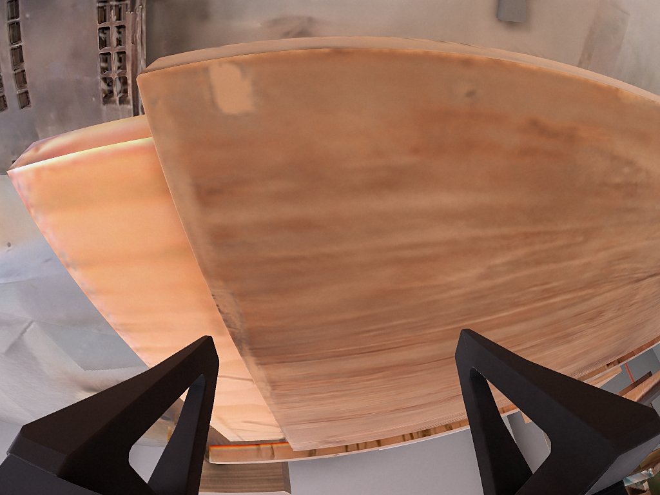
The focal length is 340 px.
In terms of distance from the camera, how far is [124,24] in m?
0.506

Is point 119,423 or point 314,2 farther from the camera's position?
point 314,2

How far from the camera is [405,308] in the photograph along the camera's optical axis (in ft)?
0.385

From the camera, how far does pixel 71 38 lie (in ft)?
1.592

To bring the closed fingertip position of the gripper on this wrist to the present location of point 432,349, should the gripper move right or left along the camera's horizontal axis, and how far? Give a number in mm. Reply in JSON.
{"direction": "right", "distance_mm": 45}

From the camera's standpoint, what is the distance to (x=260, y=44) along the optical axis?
0.190ft

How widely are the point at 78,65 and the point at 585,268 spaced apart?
0.910 m

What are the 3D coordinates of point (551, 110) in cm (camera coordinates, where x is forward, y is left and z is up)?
(6.6, -5.5, 3.4)

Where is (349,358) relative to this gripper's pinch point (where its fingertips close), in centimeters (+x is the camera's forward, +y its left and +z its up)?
(2.5, -0.6, -1.2)

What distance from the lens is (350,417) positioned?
0.704ft

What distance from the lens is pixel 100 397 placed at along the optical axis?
6.1 centimetres

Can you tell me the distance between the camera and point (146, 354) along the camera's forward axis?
147 millimetres

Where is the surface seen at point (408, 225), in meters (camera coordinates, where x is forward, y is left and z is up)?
(0.088, -0.021, 0.006)

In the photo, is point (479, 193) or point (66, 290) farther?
point (66, 290)

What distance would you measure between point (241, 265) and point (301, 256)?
0.055ft

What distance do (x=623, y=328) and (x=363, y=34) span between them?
826 mm

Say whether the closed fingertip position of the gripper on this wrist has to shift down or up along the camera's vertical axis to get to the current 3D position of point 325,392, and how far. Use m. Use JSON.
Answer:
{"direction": "down", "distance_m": 0.041}

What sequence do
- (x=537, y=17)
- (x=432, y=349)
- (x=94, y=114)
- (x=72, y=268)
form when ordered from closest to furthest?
(x=72, y=268), (x=432, y=349), (x=94, y=114), (x=537, y=17)

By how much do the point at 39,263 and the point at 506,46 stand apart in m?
1.948

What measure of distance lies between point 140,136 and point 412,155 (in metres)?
0.067

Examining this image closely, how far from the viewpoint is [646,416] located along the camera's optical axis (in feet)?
0.130

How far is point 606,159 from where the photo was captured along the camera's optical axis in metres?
0.079

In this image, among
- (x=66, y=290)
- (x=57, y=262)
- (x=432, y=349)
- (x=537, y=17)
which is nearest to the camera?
(x=432, y=349)

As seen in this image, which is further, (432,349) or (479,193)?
(432,349)

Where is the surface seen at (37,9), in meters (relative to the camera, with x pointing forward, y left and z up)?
(0.403, 0.652, 0.530)

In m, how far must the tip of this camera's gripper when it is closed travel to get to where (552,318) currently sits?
0.126

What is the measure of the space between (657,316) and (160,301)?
455 mm
